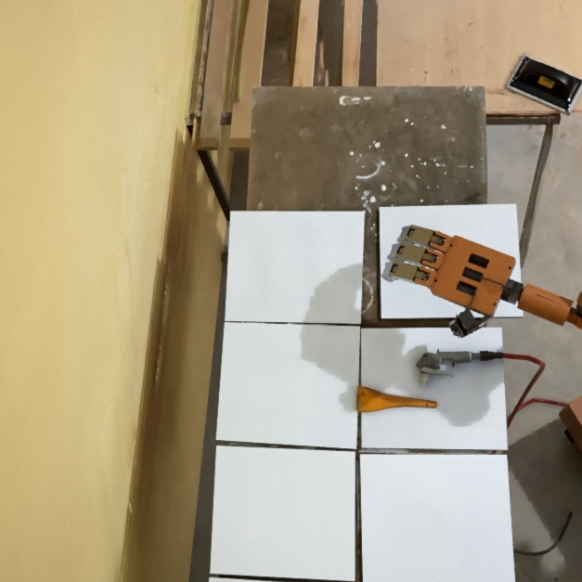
1. How far off is the red air hose at (527, 390) from whoever took this picture?
[A] 1.1 meters [B] 0.8 meters [C] 2.2 meters [D] 1.5 meters
C
2. Is the point at (262, 503) or is the black hand sanding block at (530, 72) the farther one from the camera?
[A] the black hand sanding block at (530, 72) [B] the point at (262, 503)
A
3. What's the depth of the point at (224, 28) in this frame?
[A] 4.6 meters [B] 1.3 meters [C] 2.5 meters
C
4. Who's farther from the camera here, the point at (499, 474) or the point at (474, 72)?
[A] the point at (474, 72) [B] the point at (499, 474)
A
5. What distance separates the red air hose at (527, 390) from the point at (286, 452)?
[A] 0.2 meters [B] 1.2 meters [C] 0.7 meters [D] 0.4 meters
C
6. Please estimate how far the point at (262, 503) lies from the black hand sanding block at (530, 72).
[A] 0.2 meters [B] 0.4 meters [C] 1.3 meters [D] 0.7 meters
C
7. How distant is the point at (474, 72) from the point at (224, 28)?
[A] 1.4 meters [B] 0.7 meters
B
